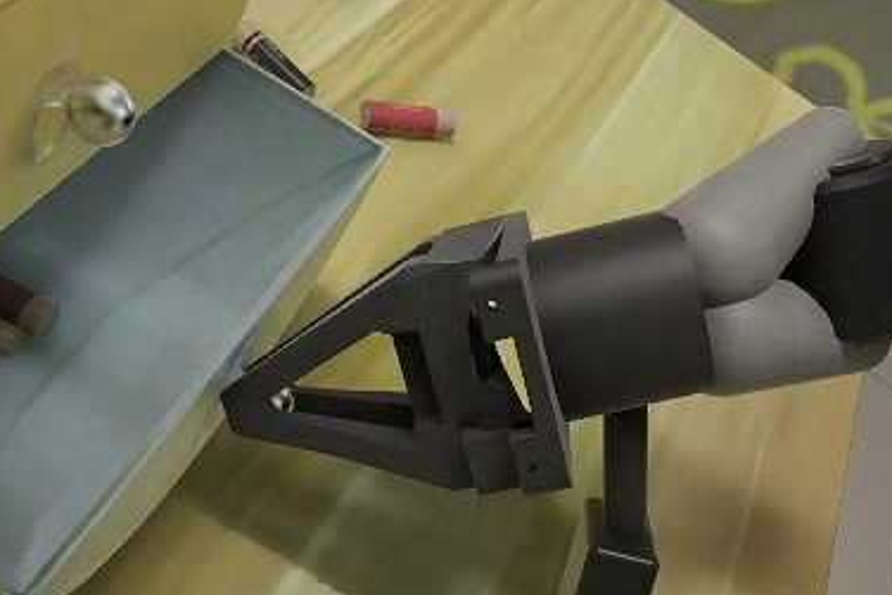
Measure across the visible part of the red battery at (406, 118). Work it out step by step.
Real size ≈ 5.2 cm
Edge pixels: (360, 113), (457, 124)
Size in the image = √((457 − 360)² + (124 − 113)²) = 98 px
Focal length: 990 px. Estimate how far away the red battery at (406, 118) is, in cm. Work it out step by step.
Depth = focal length × real size ÷ size in the image = 990 × 5.2 ÷ 98 = 52.5 cm
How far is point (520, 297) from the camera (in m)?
0.250
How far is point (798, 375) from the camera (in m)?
0.301
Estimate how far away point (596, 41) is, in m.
0.656
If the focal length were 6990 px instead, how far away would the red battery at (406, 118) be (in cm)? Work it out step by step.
Depth = focal length × real size ÷ size in the image = 6990 × 5.2 ÷ 98 = 370.9 cm
